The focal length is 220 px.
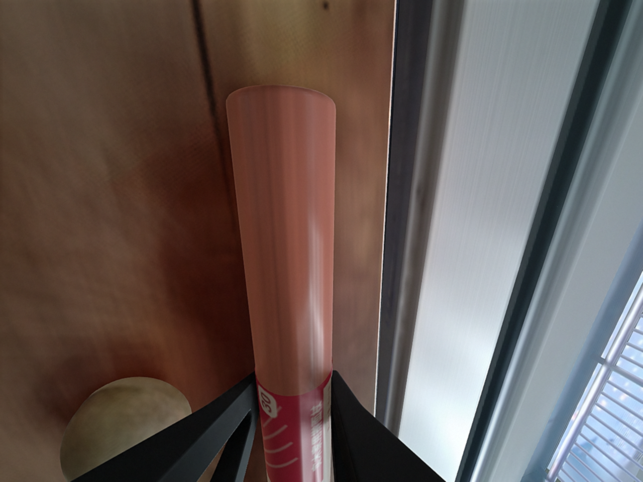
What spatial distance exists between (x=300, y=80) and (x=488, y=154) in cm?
13.0

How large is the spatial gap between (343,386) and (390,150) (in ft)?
0.382

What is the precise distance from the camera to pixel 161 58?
0.072 metres

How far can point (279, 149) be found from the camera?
5.4 centimetres

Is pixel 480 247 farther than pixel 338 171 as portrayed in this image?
Yes

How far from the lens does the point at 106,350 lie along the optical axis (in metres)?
0.094

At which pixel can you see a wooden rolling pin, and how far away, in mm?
(295, 348), 72 mm

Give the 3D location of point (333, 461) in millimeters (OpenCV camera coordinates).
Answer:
(4, 79, 80)

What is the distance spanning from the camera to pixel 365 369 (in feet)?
0.457

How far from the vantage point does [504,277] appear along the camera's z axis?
0.187m

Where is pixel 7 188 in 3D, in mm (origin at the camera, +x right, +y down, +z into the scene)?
(-101, -17, 71)

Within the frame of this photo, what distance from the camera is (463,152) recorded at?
0.453ft

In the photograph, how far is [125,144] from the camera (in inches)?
2.98

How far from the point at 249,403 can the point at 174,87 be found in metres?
0.114

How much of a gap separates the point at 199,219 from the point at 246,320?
5.2 centimetres

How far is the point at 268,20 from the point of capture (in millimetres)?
76

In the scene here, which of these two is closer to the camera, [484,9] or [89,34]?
[89,34]

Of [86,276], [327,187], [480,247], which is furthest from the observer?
[480,247]
